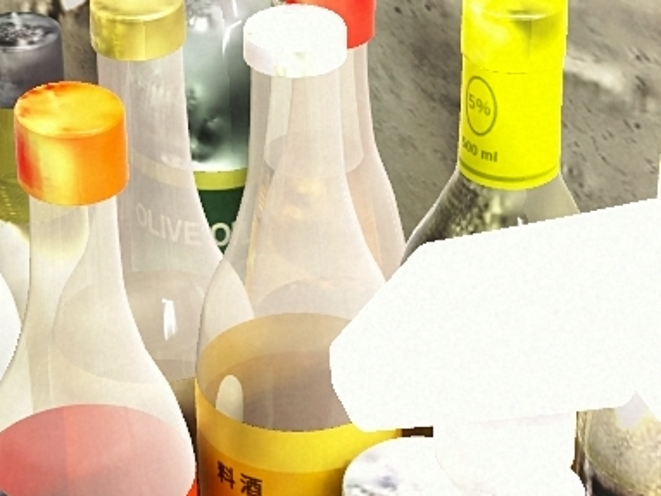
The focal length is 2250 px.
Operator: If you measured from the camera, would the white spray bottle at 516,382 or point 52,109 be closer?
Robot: The white spray bottle at 516,382
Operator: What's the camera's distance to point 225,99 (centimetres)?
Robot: 79.6 centimetres
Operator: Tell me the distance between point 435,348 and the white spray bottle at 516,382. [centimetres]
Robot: 2.4 centimetres
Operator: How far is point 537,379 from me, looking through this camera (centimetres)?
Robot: 51.0 centimetres
